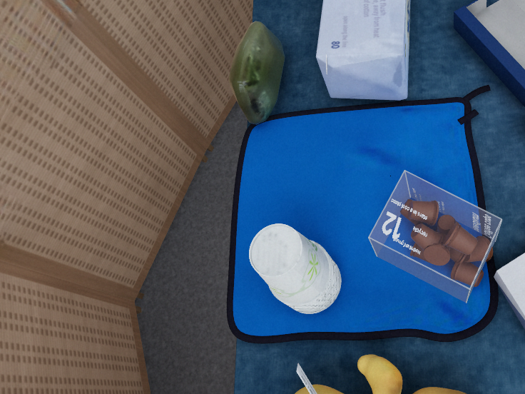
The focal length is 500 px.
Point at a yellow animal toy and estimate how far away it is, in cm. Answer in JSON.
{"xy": [374, 371], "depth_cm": 49.1}
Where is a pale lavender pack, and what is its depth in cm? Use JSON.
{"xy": [364, 69], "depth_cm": 60.1}
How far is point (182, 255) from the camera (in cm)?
148.4
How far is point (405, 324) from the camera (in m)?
0.560
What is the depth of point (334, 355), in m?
0.567
